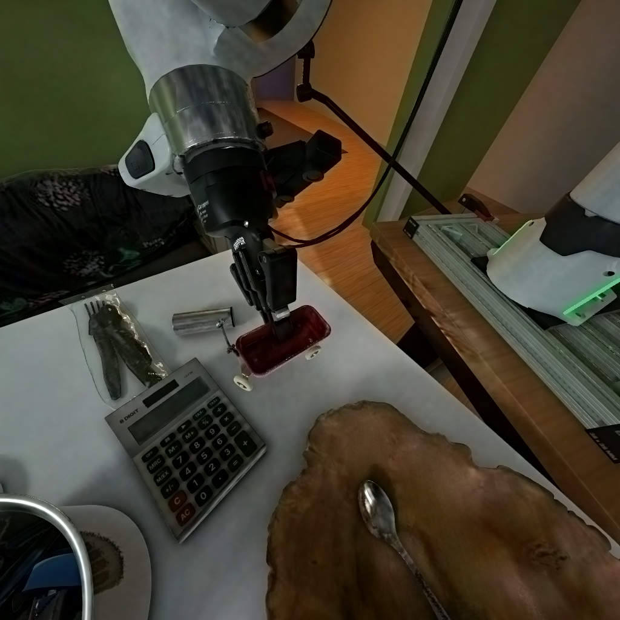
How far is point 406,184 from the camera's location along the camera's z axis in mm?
1633

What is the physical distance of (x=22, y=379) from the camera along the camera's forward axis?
0.273 m

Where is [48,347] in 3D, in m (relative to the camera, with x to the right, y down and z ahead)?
(-0.354, 0.050, 0.301)

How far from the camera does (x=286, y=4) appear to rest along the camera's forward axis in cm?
14.1

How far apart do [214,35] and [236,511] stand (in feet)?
1.310

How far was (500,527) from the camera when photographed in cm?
21.2

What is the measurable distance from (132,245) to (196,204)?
2.047 feet

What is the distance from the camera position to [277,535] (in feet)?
0.587

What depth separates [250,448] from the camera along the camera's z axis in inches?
9.56

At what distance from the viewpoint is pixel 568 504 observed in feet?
0.842

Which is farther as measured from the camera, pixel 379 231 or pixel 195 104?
pixel 379 231

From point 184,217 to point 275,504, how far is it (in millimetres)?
732

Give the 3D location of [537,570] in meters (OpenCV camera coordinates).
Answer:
(0.196, 0.225, 0.192)

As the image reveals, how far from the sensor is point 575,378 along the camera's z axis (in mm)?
300

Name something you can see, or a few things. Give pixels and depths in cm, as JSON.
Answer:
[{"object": "red wagon", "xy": [309, 326], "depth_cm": 26.8}, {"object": "grey plastic cutlery", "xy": [100, 315], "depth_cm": 31.9}, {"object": "grey calculator", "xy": [193, 419], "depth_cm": 25.3}, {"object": "silver cylinder", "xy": [200, 324], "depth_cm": 32.0}, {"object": "silver spoon", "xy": [373, 514], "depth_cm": 22.0}]

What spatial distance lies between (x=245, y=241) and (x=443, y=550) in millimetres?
348

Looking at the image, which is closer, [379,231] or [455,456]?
[455,456]

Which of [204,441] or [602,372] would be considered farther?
[602,372]
